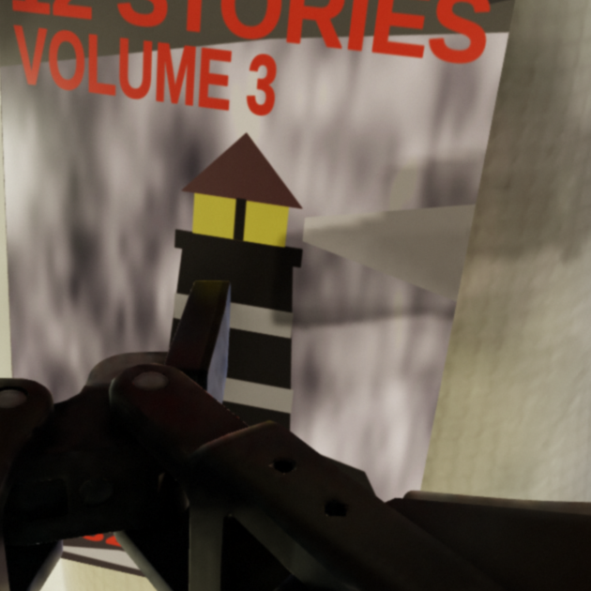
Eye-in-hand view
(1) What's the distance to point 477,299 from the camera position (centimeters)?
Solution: 19.9 centimeters
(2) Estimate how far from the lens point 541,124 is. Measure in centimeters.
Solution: 18.5 centimeters
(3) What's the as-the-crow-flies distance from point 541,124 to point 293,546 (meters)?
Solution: 0.139 meters
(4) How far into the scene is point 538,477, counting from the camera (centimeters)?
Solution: 22.9 centimeters
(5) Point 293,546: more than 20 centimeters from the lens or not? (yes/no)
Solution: no
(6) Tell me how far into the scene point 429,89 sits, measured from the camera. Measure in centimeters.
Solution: 14.6 centimeters
